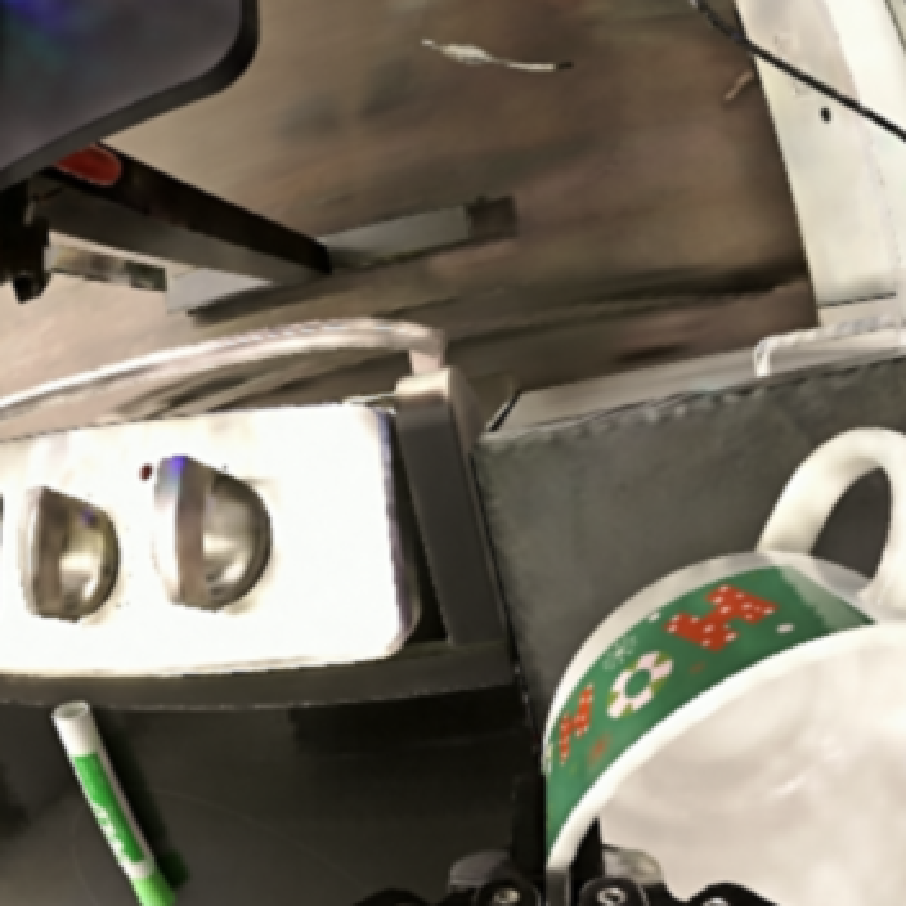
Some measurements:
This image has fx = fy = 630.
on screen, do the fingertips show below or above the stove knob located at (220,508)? Below.
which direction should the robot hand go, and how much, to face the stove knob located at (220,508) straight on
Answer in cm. 11.9 cm to the left / 5.6 cm up.
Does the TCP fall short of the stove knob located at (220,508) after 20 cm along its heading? No.
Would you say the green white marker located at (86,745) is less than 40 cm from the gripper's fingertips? Yes.
